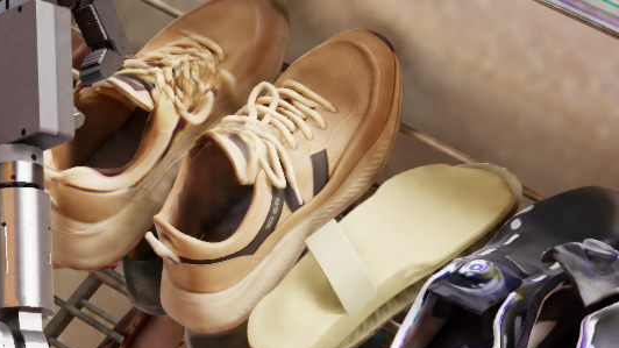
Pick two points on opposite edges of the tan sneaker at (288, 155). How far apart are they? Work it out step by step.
Real span ≈ 28.4 cm
Opposite edges: (160, 296), (391, 44)
Span in pixels = √((391 − 160)² + (296 − 44)²) = 342 px
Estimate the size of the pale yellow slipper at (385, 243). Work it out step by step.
Real span ≈ 23.7 cm
Opposite edges: (250, 347), (482, 170)
Span in pixels = √((482 − 250)² + (347 − 170)²) = 292 px
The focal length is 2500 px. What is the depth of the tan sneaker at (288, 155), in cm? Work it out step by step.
Depth = focal length × real span ÷ span in pixels = 2500 × 28.4 ÷ 342 = 207.6 cm
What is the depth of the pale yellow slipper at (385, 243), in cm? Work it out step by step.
Depth = focal length × real span ÷ span in pixels = 2500 × 23.7 ÷ 292 = 202.9 cm
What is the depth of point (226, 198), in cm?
208.1
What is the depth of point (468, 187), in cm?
199.8
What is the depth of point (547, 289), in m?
1.86
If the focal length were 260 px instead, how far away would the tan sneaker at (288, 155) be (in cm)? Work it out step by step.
Depth = focal length × real span ÷ span in pixels = 260 × 28.4 ÷ 342 = 21.6 cm
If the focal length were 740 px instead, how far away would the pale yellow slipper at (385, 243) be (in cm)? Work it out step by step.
Depth = focal length × real span ÷ span in pixels = 740 × 23.7 ÷ 292 = 60.1 cm
